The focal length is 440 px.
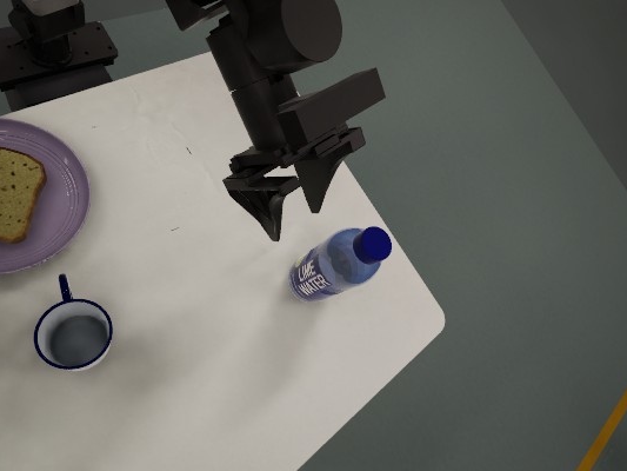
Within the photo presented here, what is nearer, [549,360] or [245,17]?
[245,17]

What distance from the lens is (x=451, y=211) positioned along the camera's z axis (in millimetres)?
1936

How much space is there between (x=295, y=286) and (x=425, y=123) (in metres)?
1.61

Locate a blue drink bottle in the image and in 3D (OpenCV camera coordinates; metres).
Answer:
(346, 253), at (0.039, 0.021, 0.521)

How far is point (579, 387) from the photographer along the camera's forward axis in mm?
1926

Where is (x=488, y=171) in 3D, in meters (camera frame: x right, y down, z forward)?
(0.834, -0.306, 2.111)

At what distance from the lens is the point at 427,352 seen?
1671 mm

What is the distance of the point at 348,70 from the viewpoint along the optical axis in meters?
1.95

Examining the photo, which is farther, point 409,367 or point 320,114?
point 409,367

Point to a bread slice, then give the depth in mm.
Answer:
(0, 176), 534 mm

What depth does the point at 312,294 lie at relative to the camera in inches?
24.50

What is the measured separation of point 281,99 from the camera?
0.39 m

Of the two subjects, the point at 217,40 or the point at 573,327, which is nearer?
the point at 217,40

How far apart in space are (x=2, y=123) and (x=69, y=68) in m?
0.23

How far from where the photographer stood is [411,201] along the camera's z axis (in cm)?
186.1

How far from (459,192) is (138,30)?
144.6cm

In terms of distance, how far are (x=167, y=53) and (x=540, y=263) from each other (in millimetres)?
1825

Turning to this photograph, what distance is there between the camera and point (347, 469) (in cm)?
142.1

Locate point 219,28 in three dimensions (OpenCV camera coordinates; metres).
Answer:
(-0.078, -0.172, 0.370)

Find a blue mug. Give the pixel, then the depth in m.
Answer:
[85, 334], 0.537 m
